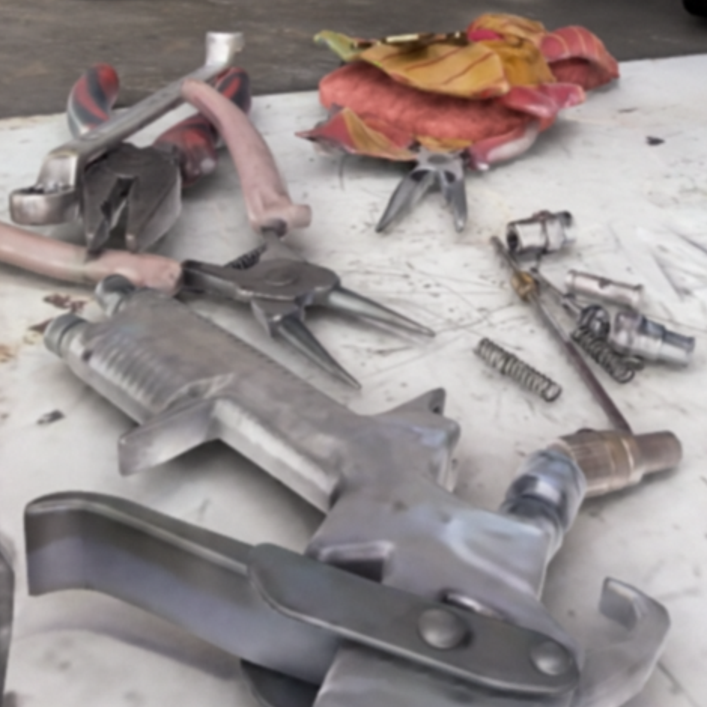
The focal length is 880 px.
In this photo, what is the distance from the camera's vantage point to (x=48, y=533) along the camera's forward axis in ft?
0.541

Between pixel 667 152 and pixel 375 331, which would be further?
pixel 667 152

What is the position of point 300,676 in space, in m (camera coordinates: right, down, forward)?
(-0.008, 0.053, 0.161)

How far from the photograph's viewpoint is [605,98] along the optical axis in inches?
18.35

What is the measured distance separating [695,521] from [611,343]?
0.214 feet

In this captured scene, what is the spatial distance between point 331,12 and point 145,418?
49.6 cm

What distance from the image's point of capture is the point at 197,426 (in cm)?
20.8

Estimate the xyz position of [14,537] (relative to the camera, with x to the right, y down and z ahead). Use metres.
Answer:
(-0.070, 0.037, 0.200)

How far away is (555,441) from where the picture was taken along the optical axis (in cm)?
20.8

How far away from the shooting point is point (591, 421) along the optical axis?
233 millimetres

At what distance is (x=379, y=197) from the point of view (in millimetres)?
347

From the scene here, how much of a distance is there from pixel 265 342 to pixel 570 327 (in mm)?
93

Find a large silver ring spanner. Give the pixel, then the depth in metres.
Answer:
(36, 208), 0.283 metres

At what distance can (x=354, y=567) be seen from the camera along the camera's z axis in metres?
0.165

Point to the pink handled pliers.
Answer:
(276, 291)

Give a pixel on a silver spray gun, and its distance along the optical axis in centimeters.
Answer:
[455, 694], 14.0 centimeters

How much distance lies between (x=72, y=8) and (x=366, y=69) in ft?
0.966

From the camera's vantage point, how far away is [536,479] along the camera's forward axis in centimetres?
18.4
